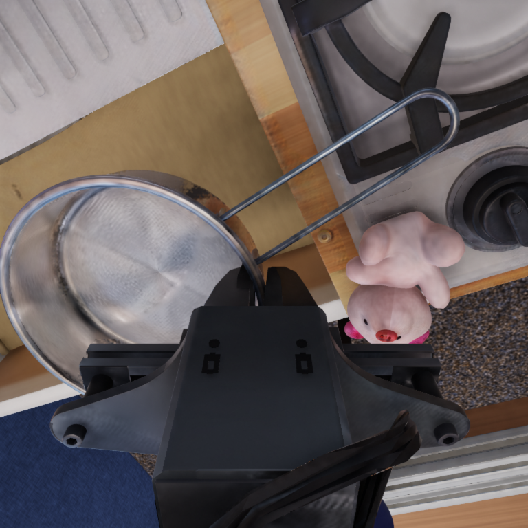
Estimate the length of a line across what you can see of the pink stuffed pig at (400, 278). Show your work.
Real span ≈ 4.7 cm
Edge pixels: (347, 263), (450, 294)
Span in pixels = √((450 - 347)² + (294 - 263)²) = 108 px
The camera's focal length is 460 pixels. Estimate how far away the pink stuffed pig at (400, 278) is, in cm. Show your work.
Distance = focal length · real span / span in pixels = 460 · 4.7 / 108 = 20.0 cm
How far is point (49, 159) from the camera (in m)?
0.331
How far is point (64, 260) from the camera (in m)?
0.186
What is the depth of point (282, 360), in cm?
8.0
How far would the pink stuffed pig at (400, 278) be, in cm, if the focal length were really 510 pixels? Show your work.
Distance = focal length · real span / span in pixels = 510 · 4.7 / 108 = 22.2 cm
